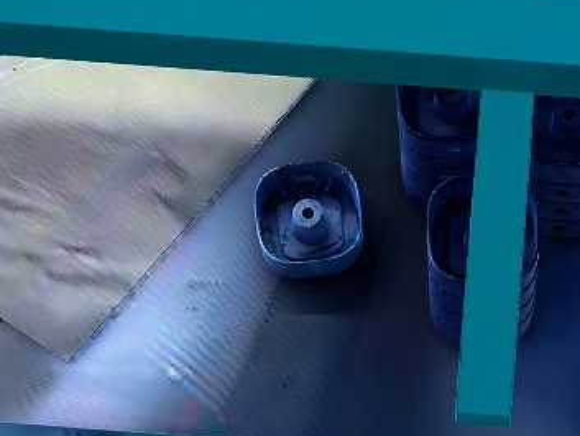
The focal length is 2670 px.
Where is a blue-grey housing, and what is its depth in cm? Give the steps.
Location: (311, 247)
Edge pixels: (300, 163), (316, 276)
Size in the image = √((316 - 300)² + (276 - 163)²) = 114 px
True size ≈ 8.8 cm
Depth = focal length · true size / size in the image = 2670 · 8.8 / 114 = 206.1 cm
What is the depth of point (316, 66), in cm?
123.0
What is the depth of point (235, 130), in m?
2.112
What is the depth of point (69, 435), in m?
2.020
